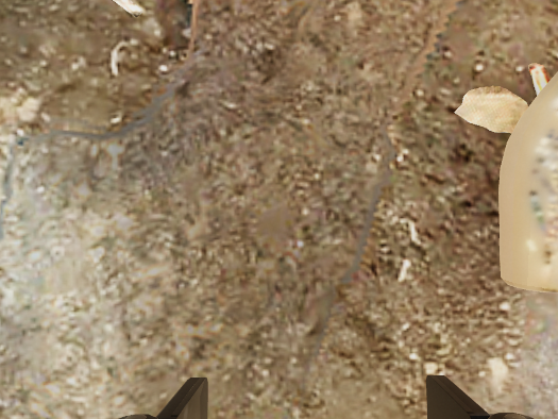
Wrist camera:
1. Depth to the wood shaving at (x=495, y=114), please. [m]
0.244
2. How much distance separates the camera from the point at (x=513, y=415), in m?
0.090
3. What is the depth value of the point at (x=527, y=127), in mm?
216
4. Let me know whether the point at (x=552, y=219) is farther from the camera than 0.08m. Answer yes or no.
Yes.
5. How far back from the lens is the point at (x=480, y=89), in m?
0.243
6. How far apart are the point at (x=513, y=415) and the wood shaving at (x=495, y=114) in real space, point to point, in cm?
20.3
